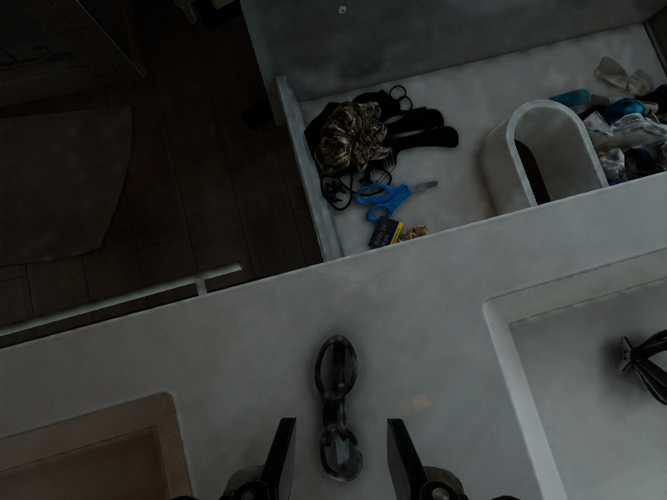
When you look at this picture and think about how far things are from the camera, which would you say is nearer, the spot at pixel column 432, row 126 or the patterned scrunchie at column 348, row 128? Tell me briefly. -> The patterned scrunchie at column 348, row 128, I think.
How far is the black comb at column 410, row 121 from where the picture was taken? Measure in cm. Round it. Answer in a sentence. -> It's roughly 46 cm from the lens.
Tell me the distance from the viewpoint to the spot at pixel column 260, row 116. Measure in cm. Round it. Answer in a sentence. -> That's 102 cm.
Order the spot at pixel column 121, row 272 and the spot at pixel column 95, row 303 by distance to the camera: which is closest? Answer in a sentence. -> That's the spot at pixel column 95, row 303.
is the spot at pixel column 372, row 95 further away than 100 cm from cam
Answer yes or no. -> no
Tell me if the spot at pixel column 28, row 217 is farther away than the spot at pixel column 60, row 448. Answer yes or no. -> yes
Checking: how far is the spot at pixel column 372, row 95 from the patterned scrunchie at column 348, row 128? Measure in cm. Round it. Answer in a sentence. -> It's about 11 cm.
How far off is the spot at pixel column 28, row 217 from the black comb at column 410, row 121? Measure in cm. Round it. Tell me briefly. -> ~137 cm
